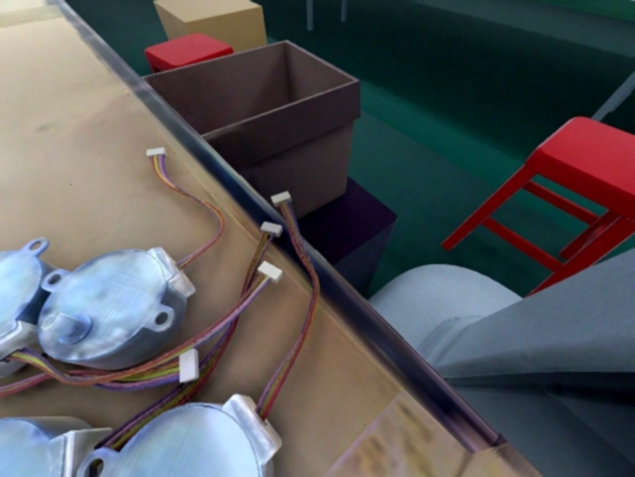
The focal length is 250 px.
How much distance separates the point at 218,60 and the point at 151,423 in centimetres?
58.0

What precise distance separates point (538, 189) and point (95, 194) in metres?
1.22

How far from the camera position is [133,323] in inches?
2.95

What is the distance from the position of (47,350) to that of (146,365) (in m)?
0.03

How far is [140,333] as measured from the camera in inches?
2.92

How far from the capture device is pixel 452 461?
70 mm

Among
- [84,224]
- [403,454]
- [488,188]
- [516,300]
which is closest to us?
[403,454]

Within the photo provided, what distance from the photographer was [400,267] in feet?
3.11

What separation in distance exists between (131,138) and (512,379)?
1.290ft

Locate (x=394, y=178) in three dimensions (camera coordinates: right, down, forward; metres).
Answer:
(0.382, -0.298, 1.234)

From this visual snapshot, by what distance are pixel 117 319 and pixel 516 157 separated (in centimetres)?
173.6

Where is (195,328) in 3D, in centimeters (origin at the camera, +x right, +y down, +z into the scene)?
(-4.5, 3.3, 9.1)

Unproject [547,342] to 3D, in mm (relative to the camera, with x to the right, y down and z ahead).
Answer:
(179, 81, 194)

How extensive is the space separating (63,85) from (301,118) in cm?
26.8

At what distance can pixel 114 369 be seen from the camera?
81 millimetres

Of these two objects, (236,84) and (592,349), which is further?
(236,84)

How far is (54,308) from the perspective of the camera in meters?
0.08

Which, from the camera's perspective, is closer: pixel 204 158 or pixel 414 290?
pixel 204 158

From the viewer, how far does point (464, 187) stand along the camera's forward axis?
1.20 m

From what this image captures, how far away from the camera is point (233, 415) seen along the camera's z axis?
62 mm

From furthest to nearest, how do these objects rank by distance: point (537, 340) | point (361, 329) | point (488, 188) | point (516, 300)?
1. point (488, 188)
2. point (516, 300)
3. point (537, 340)
4. point (361, 329)

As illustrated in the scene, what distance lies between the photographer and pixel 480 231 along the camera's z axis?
1046mm

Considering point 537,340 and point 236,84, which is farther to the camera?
point 236,84
